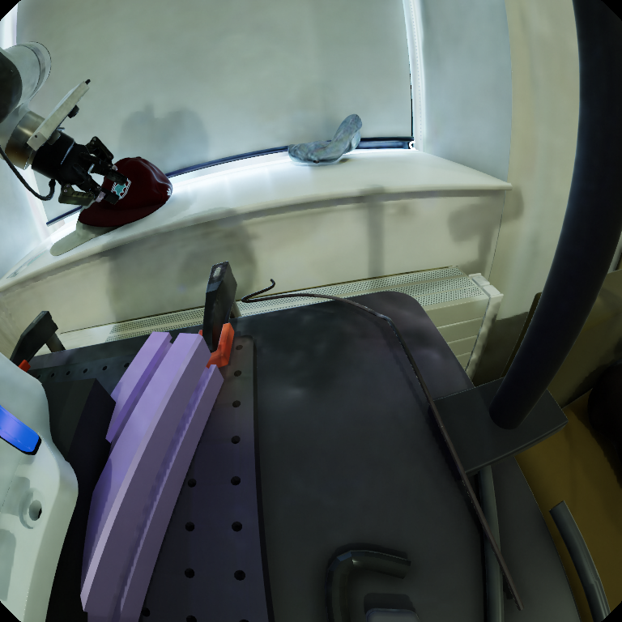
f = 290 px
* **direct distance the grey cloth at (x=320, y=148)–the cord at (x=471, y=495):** 67 cm
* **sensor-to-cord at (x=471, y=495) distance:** 11 cm
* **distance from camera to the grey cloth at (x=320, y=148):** 59 cm
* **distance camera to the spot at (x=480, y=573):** 8 cm
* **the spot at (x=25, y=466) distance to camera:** 6 cm
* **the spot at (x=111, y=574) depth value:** 6 cm
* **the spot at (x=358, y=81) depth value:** 63 cm
